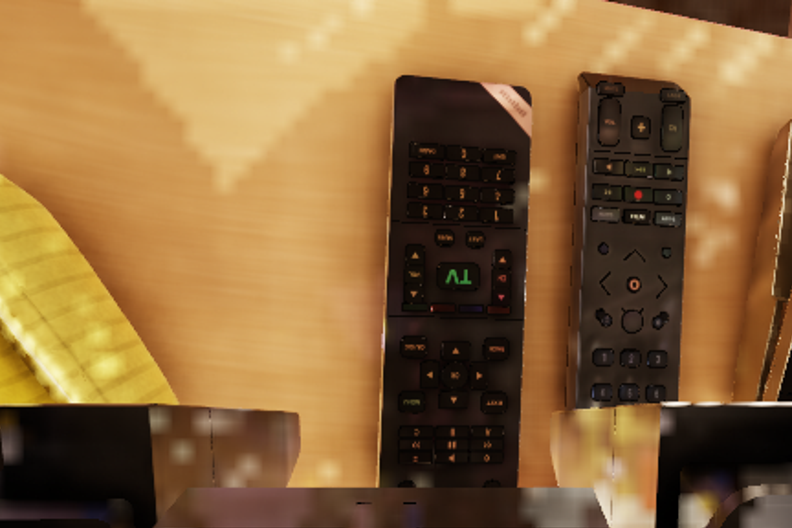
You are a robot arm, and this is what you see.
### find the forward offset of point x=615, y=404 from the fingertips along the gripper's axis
About 10.1 centimeters

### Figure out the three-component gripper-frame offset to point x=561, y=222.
5.2 centimeters right; 4.3 centimeters up; 12.7 centimeters forward

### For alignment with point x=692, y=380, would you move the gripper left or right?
Right

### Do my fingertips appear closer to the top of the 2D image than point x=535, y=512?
Yes

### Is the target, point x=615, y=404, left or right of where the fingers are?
Right

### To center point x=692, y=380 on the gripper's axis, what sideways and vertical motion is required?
11.0 centimeters right; 2.5 centimeters down

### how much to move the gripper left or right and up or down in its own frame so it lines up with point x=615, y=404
7.1 centimeters right; 2.7 centimeters down

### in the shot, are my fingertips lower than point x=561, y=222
Yes

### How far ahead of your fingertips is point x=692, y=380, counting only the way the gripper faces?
About 12.7 centimeters

